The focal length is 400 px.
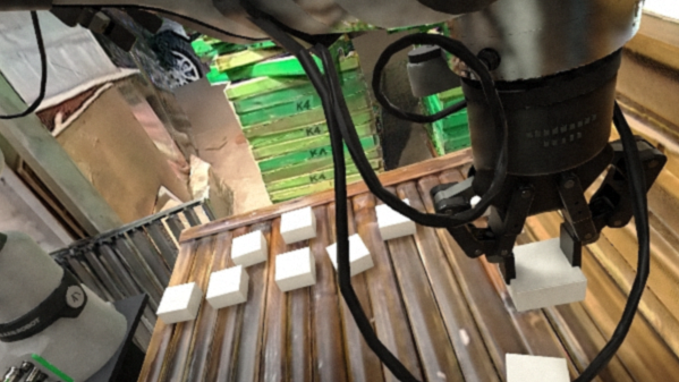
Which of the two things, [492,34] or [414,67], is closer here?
[492,34]

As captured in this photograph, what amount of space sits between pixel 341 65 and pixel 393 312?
1.048 m

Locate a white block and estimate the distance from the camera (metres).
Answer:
(551,279), 0.314 metres

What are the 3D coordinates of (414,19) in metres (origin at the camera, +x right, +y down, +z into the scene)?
(0.023, -0.053, 0.129)

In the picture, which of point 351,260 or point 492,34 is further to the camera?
point 351,260

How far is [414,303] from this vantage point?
1.511ft

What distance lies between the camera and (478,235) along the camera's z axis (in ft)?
1.009

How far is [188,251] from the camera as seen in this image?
65.7 cm

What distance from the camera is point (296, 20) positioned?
155 millimetres

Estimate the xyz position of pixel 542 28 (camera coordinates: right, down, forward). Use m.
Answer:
(0.086, -0.069, 0.182)

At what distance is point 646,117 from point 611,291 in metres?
0.169

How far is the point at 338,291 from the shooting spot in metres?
0.506

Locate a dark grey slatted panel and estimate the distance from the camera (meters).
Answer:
(187,208), 0.868 meters

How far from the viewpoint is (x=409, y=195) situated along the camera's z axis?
0.613m

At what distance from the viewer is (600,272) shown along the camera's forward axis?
0.433m

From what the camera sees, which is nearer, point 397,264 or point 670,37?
point 670,37

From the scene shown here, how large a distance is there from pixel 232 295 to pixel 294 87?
38.80 inches

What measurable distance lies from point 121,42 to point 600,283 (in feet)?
1.786

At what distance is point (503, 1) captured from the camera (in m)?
0.181
